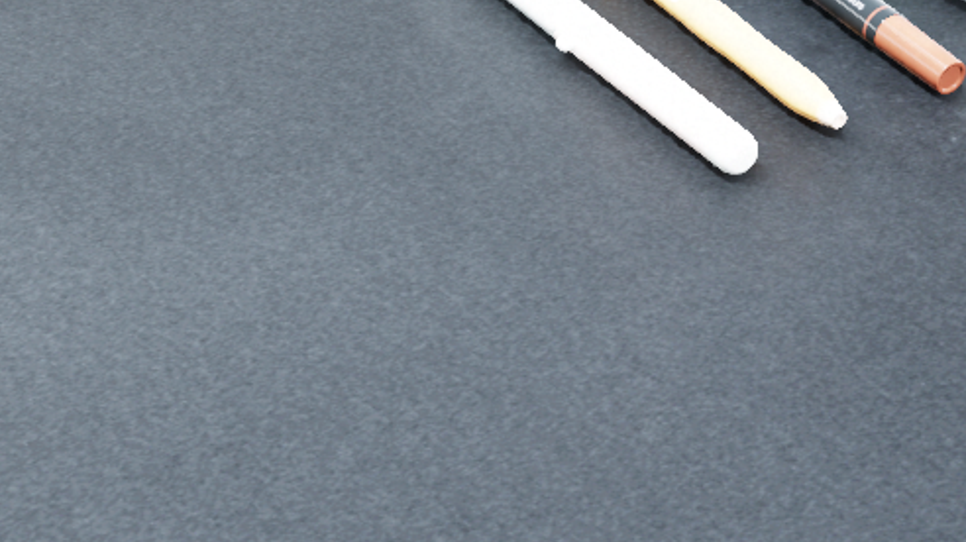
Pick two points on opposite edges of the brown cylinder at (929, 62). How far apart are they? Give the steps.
Actual span ≈ 2.6 cm
Edges: (881, 25), (959, 86)
Apparent span = √((959 - 881)² + (86 - 25)²) = 99 px
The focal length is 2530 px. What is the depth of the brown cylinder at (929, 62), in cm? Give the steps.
Depth = focal length · actual span / apparent span = 2530 · 2.6 / 99 = 66.4 cm
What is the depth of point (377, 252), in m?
0.581
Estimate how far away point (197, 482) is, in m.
0.518
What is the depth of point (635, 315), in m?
0.564
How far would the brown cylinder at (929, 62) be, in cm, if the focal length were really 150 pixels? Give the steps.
Depth = focal length · actual span / apparent span = 150 · 2.6 / 99 = 3.9 cm
